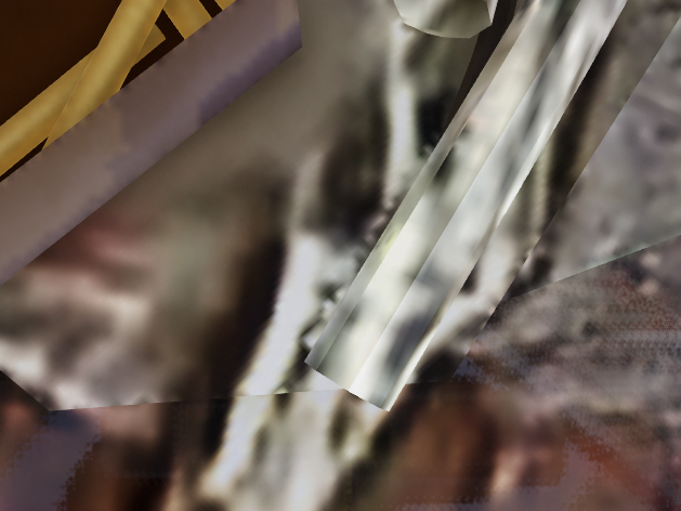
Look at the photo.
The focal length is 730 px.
(1) Estimate depth: pixel (383, 24).
A. 0.183m
B. 0.095m
Solution: A.
(2) What's the z-distance of pixel (290, 320) from the camera?
A. 0.087m
B. 0.175m
Solution: B.
(3) From the viewpoint of this shot, is pixel (144, 151) under 0.09m away?
A. Yes
B. No
Solution: B.
(4) Estimate the camera's range to pixel (402, 1).
A. 0.105m
B. 0.040m
C. 0.065m
D. 0.170m
Solution: D.
(5) How far back from the lens is pixel (169, 383)?
A. 0.822m
B. 0.377m
C. 0.173m
Solution: C.
